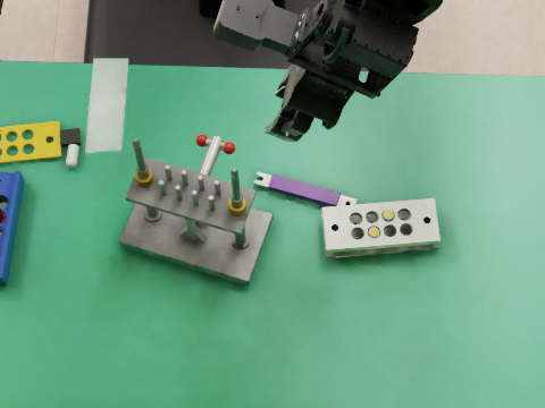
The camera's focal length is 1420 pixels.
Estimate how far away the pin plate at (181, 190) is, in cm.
170.2
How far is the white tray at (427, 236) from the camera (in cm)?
184.0
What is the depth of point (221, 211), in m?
1.726
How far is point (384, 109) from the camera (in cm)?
193.4
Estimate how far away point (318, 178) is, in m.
1.890
